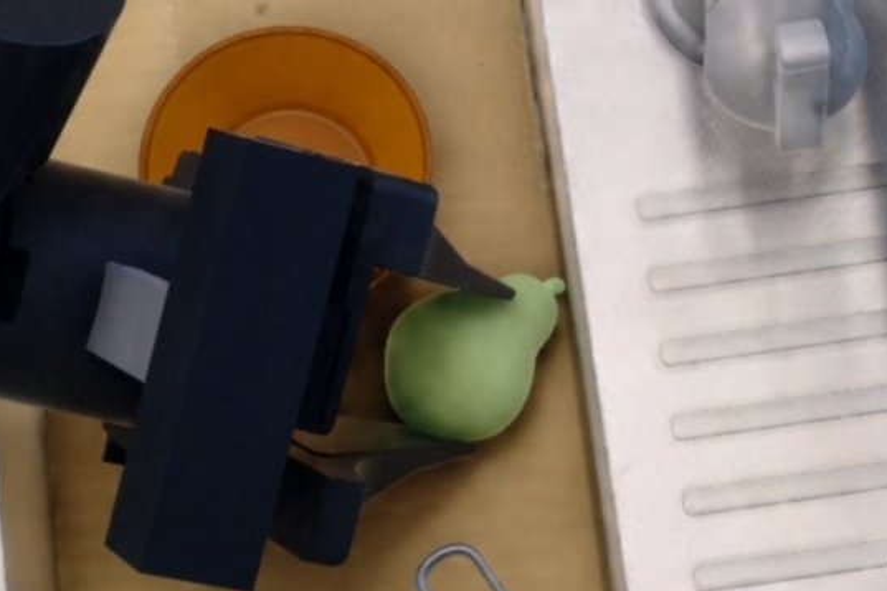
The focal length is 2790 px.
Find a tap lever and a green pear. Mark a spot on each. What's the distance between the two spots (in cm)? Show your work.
Tap lever: at (818, 76), depth ≈ 58.2 cm
Green pear: at (451, 365), depth ≈ 71.9 cm
Gap in the image plane ≈ 9.7 cm
Depth gap = 71.9 - 58.2 = 13.7 cm
Total distance = √(gap in the image plane² + depth gap²) = √(9.7² + 13.7²) = 16.8 cm
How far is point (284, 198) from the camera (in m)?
0.56
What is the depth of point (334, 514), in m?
0.63
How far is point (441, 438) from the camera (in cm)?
73.0
